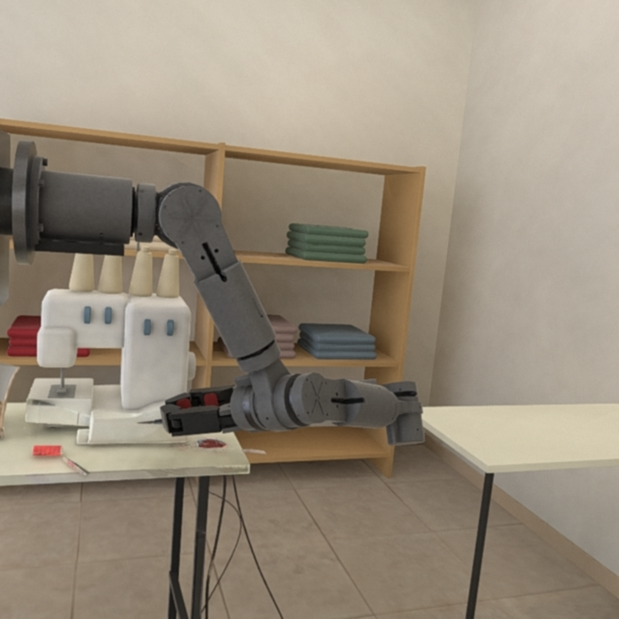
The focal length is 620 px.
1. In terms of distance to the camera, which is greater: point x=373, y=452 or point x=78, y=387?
Point x=373, y=452
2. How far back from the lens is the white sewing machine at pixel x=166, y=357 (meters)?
1.28 metres
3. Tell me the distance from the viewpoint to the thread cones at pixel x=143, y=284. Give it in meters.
1.34 metres
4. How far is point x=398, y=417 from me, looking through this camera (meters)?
1.09 metres
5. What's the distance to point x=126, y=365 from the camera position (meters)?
1.26 metres
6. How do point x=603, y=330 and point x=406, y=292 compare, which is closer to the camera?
Point x=603, y=330
